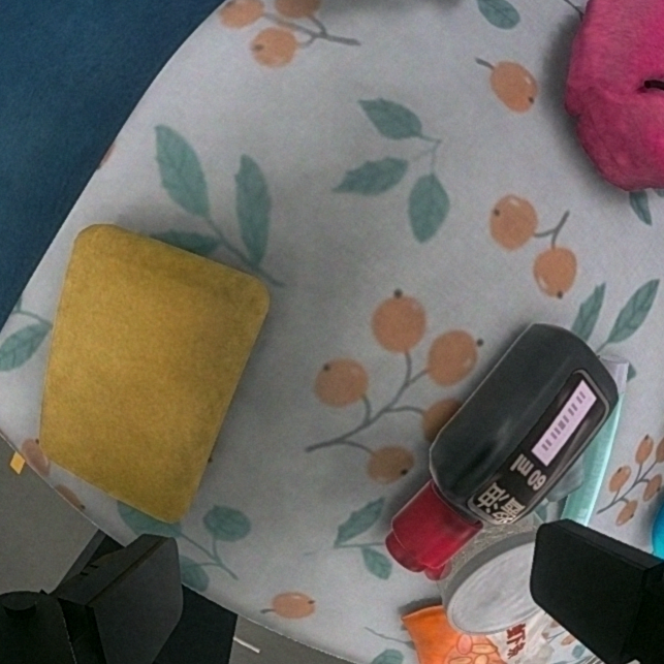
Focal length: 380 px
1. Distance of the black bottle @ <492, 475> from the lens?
11.8 centimetres.
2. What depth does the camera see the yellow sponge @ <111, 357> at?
11.2 centimetres.
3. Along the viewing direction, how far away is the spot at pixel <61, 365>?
11.1 centimetres.
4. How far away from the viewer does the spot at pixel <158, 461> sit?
11.9 centimetres.
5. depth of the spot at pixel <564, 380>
11.4 centimetres.
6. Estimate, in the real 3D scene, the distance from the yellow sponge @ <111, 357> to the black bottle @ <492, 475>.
13.5 centimetres.
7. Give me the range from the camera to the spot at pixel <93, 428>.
11.6 centimetres.
